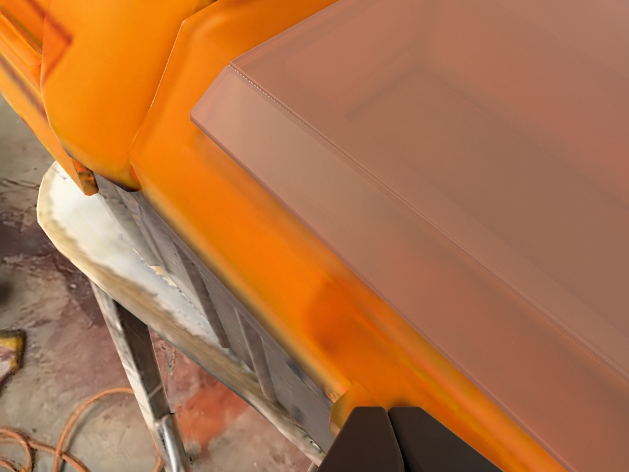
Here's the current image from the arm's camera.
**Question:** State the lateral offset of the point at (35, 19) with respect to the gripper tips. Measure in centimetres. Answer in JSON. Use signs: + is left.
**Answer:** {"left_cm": 7.9}

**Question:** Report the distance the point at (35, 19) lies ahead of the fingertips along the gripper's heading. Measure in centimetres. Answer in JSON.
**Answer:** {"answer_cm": 8.4}

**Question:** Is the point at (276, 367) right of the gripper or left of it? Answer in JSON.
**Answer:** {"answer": "left"}

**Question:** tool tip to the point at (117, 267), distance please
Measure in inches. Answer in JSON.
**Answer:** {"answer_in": 9.6}

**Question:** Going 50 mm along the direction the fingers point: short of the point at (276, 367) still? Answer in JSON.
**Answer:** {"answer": true}

